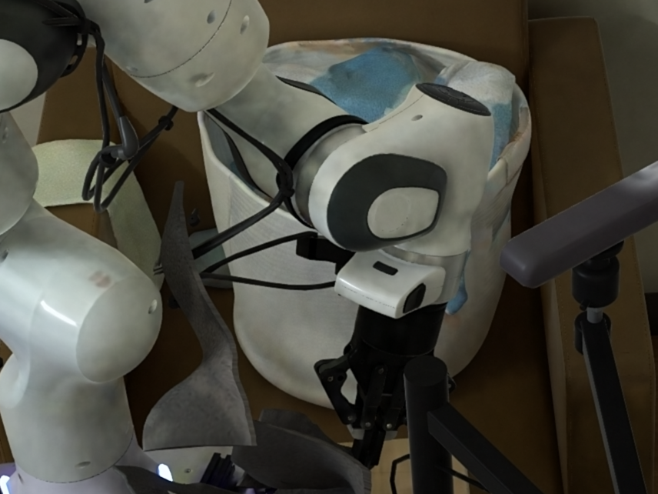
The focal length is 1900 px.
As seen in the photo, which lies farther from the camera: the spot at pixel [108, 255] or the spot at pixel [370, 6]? The spot at pixel [370, 6]
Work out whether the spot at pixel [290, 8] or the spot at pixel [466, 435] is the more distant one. The spot at pixel [290, 8]
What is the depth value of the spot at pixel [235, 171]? Roughly 243 centimetres
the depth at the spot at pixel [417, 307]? Roughly 161 centimetres
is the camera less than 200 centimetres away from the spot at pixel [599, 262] Yes
